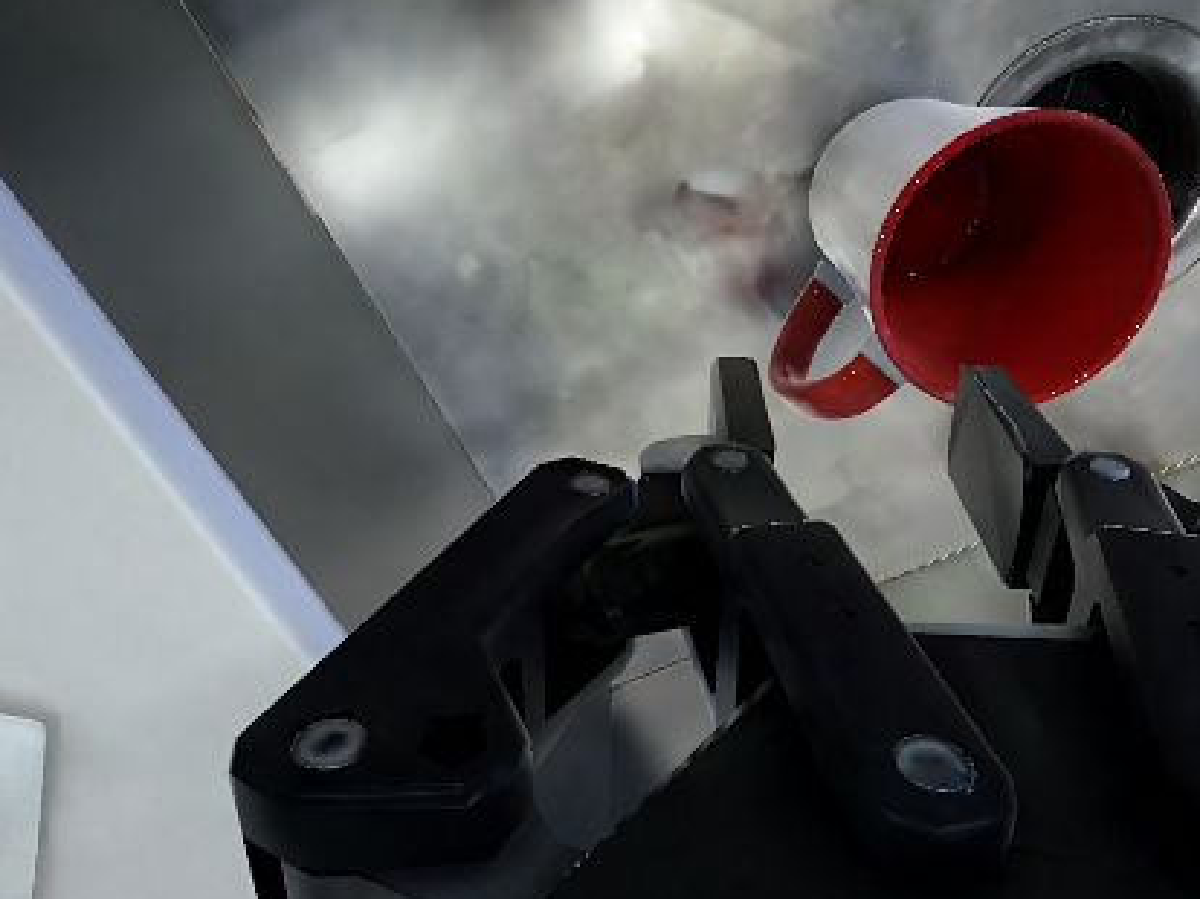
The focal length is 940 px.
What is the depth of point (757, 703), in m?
0.088
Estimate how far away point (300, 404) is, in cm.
28.5
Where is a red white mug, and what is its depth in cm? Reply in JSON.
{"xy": [1059, 291], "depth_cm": 31.2}
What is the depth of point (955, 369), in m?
0.298
